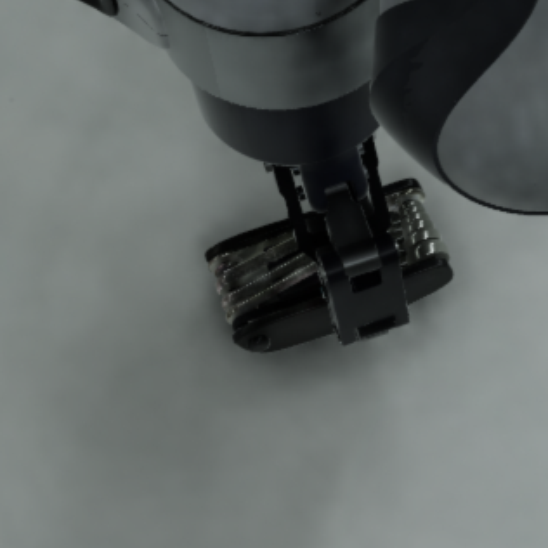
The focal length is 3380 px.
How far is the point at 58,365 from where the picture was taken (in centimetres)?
131.1

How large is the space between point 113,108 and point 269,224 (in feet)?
0.331

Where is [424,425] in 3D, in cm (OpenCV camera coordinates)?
(5.7, 5.8, 128.2)

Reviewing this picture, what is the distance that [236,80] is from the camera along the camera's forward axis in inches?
43.09

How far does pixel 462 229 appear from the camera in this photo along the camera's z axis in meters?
1.319

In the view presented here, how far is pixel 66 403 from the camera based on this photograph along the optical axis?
4.276 feet

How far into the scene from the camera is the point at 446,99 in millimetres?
956

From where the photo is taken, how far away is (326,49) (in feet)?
3.540

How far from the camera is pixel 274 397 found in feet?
4.246

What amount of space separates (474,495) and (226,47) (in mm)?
260

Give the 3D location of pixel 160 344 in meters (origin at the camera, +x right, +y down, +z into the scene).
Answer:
(-0.044, 0.027, 1.311)

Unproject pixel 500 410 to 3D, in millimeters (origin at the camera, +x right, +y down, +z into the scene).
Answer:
(86, 52, 1281)

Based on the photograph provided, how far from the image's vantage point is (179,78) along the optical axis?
53.73 inches

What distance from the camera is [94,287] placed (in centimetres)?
132.5

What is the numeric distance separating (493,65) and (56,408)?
40.4 centimetres

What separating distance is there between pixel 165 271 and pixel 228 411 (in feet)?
0.220
